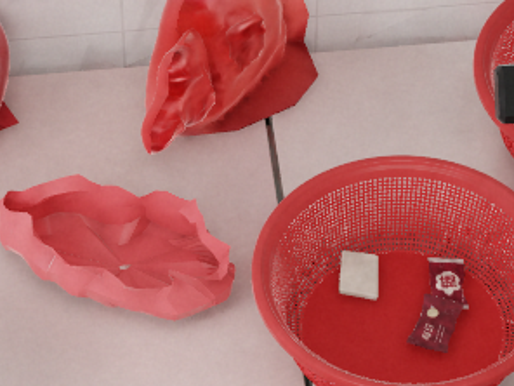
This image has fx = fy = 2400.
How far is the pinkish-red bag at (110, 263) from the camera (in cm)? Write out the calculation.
True span ~ 14.2 cm
Endpoints: (102, 303), (127, 191)
Apparent span = sqrt((127 - 102)**2 + (303 - 191)**2) = 115 px
Distance from the camera = focal length * true span / apparent span = 2400 * 14.2 / 115 = 296.3 cm
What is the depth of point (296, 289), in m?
2.79
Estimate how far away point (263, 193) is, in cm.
290.4
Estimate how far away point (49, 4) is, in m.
2.98
